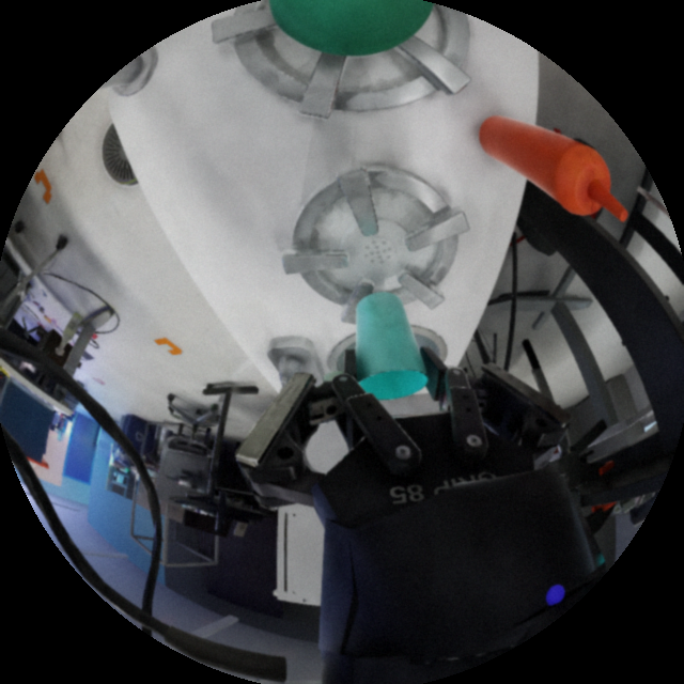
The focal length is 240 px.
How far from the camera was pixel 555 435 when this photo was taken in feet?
0.222

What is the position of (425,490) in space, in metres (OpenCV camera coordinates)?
(0.025, 0.045, 0.061)

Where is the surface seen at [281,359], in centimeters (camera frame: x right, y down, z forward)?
(-7.2, 2.1, 28.4)

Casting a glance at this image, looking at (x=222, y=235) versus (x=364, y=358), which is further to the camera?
(x=222, y=235)

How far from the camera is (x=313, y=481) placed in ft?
0.240

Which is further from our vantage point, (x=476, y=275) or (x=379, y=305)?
(x=476, y=275)

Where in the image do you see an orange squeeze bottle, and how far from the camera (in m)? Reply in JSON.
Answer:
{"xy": [498, 141], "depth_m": 0.083}

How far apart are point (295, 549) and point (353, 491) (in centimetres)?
37.4

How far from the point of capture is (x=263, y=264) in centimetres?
19.6

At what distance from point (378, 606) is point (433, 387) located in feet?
0.416

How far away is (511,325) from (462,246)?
554 millimetres

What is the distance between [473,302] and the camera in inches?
9.16

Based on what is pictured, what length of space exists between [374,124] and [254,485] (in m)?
0.195

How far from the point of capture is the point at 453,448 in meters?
0.075

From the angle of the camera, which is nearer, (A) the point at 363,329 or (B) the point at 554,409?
(B) the point at 554,409

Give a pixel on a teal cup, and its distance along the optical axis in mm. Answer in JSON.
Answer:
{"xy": [385, 325], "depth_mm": 153}

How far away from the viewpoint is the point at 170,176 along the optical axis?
0.388ft

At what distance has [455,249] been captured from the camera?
168 mm

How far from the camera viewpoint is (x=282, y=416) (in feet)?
0.289
